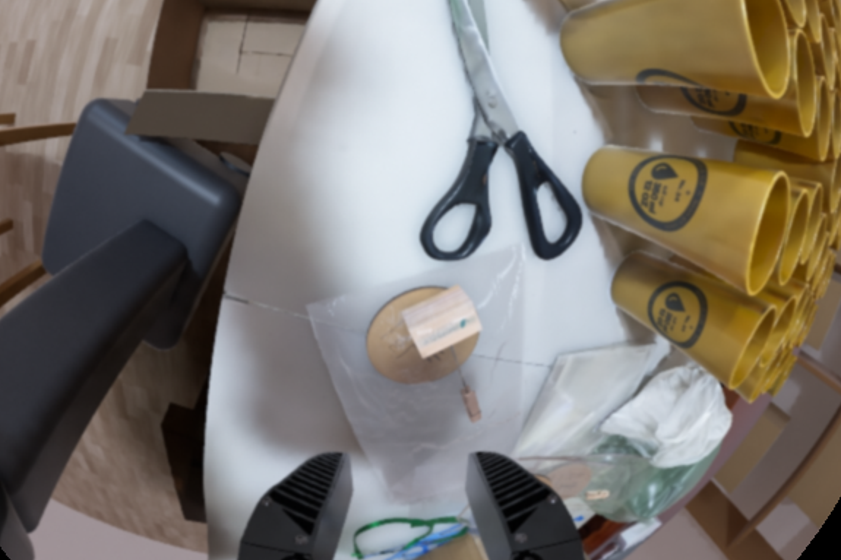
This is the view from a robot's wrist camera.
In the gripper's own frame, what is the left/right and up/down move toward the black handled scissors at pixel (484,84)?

right: 44 millimetres, then up: 187 millimetres

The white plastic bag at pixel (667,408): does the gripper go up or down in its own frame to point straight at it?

down

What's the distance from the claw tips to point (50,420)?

355 millimetres

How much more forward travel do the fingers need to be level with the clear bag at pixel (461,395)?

90 millimetres

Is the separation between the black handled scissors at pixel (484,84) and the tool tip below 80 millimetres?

no

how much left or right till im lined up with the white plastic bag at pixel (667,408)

right: 290 millimetres

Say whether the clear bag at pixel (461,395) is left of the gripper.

no

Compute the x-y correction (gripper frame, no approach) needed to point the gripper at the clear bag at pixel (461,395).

right: 37 millimetres, then down: 11 millimetres

